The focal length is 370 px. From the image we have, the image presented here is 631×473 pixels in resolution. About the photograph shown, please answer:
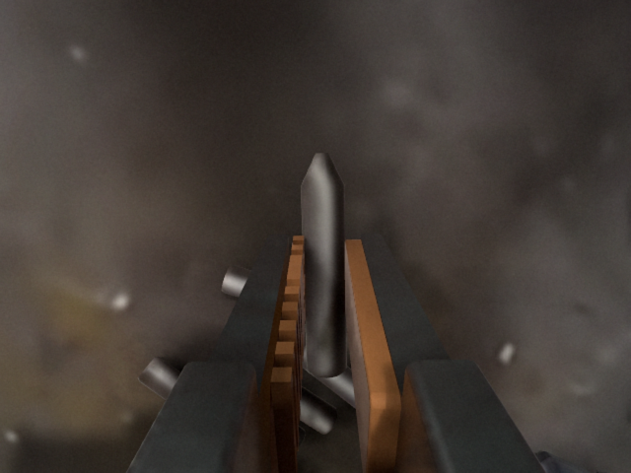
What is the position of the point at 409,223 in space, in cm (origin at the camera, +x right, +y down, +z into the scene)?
(2.7, -0.4, 10.7)

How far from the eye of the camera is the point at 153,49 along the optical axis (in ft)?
0.32

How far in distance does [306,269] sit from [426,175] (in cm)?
5.3

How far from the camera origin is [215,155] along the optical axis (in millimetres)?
104

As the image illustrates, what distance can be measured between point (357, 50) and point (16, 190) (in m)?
0.10

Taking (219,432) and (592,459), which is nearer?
(219,432)

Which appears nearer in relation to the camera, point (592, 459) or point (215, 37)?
point (215, 37)

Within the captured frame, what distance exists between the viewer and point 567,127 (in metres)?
0.10

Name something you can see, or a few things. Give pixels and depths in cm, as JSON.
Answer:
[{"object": "pointed pin", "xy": [326, 316], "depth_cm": 7.0}]

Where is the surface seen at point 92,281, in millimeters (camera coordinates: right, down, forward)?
(-67, 14, 110)

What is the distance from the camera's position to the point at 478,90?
100 mm

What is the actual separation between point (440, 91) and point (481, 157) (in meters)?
0.02

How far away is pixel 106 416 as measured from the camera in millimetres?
118

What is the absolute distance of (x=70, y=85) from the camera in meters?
0.10

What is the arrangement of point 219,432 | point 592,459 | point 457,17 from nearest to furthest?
point 219,432, point 457,17, point 592,459

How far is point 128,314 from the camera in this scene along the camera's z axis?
0.11m

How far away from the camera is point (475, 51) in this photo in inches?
3.88

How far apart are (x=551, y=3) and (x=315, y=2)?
6.2 cm
